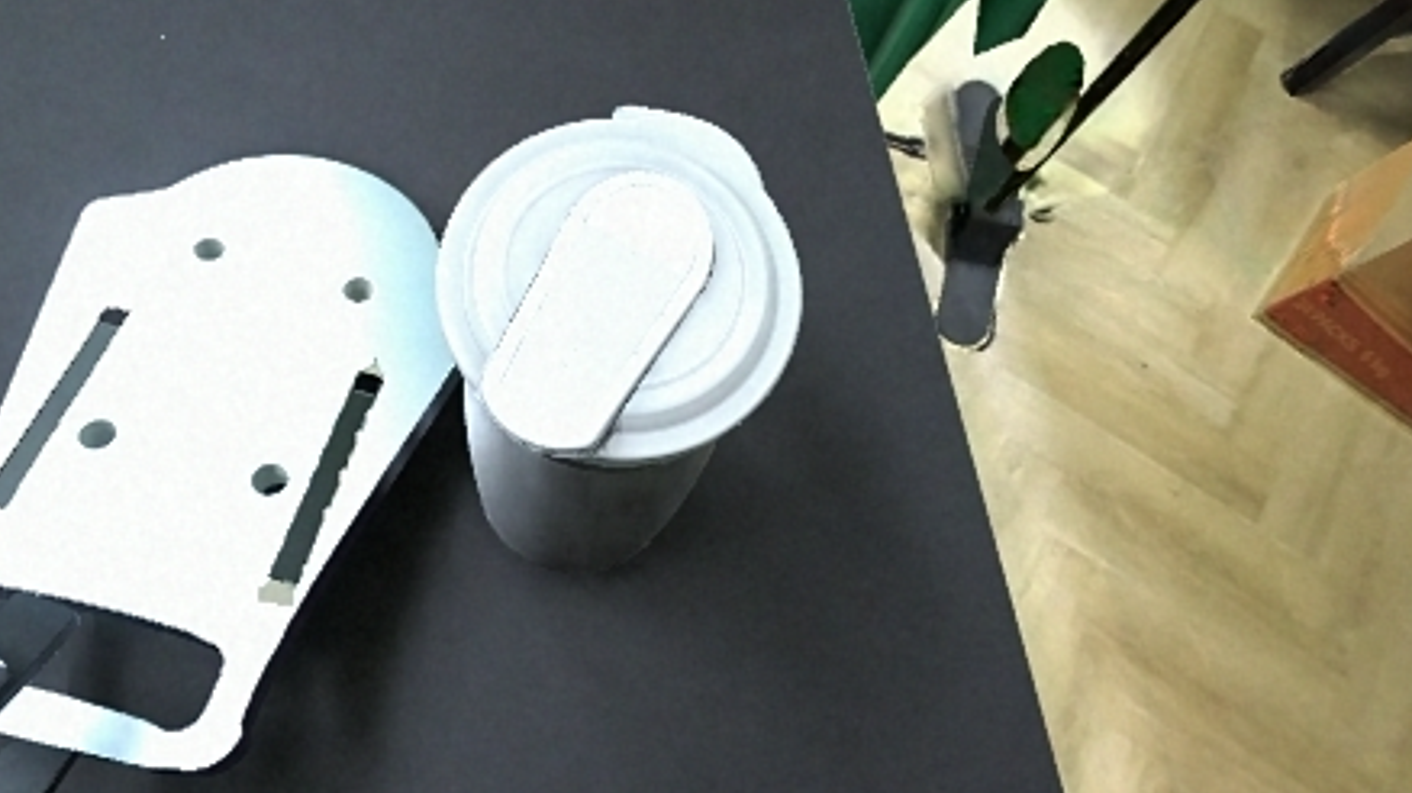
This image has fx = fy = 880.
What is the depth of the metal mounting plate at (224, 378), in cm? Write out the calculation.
Physical size ≈ 27.8 cm
Opposite edges: (52, 747), (337, 161)
Size in pixels = sqrt((337 - 52)^2 + (747 - 161)^2) = 652 px
Depth = focal length * physical size / size in pixels = 880 * 27.8 / 652 = 37.5 cm
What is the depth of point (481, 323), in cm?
20.0
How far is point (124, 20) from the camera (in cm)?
48.1
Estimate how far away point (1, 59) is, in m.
0.468
